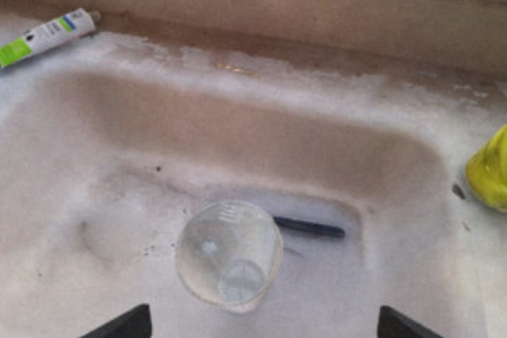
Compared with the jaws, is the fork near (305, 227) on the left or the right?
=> Pretty sure it's right.
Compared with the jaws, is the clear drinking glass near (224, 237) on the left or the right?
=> Pretty sure it's left.
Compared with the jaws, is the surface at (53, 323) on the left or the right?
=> Pretty sure it's left.
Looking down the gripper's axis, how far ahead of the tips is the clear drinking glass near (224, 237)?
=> That'd be 124 mm.
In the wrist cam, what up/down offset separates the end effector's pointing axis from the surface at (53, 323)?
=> 127 mm down.
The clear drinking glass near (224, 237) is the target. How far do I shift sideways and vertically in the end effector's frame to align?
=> Move 36 mm left and 28 mm down.
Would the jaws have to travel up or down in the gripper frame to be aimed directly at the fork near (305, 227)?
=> The gripper should go down.
